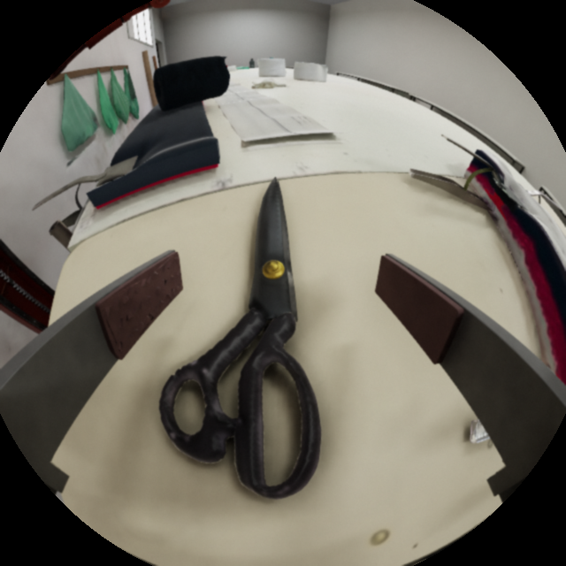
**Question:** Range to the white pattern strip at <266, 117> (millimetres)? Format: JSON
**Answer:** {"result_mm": 333}

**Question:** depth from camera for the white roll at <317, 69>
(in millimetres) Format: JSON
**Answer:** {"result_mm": 793}

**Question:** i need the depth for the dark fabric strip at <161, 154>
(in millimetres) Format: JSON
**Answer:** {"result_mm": 174}

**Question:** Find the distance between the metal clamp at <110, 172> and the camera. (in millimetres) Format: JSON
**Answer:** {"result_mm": 198}

